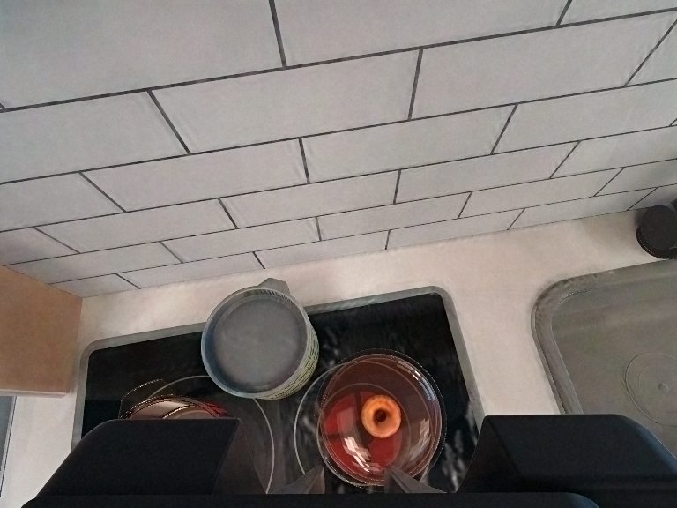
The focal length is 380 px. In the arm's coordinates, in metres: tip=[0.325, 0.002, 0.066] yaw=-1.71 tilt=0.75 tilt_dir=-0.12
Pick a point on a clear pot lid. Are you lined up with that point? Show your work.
Clear pot lid: at (360, 437)
Where the gripper would land if lowered straight down: (355, 450)
Error right in the picture ≈ 0.004 m
Error up in the picture ≈ 0.008 m
Picture right, in the arm's axes = (cos(yaw), sin(yaw)) = (cos(-1.71), sin(-1.71)) = (-0.139, -0.990)
Picture up, in the arm's axes = (-sin(yaw), cos(yaw)) = (0.990, -0.139)
Move = error right × picture right + error up × picture up = 0.004 × (-0.139, -0.990) + 0.008 × (0.990, -0.139) = (0.007, -0.005) m
Goal = tip + move = (0.325, 0.002) + (0.007, -0.005) = (0.332, -0.003) m
Distance to move = √(0.007² + (-0.005)²) = 0.009 m
Lined up (within 0.02 m)? 0.009 < 0.02, so yes
